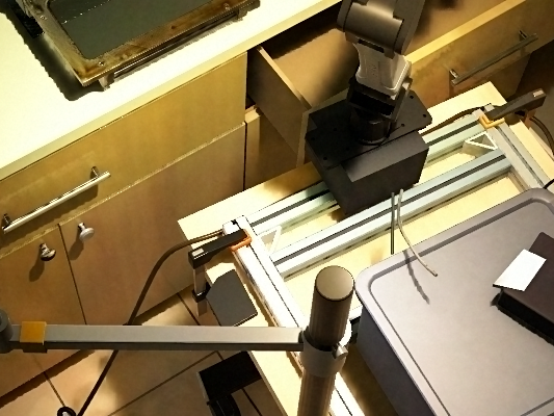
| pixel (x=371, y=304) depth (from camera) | 1.5 m |
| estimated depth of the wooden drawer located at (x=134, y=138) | 1.8 m |
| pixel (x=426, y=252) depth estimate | 1.6 m |
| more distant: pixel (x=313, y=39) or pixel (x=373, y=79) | Pixel (x=313, y=39) |
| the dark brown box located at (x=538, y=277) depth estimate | 1.5 m |
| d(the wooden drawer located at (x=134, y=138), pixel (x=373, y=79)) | 0.5 m |
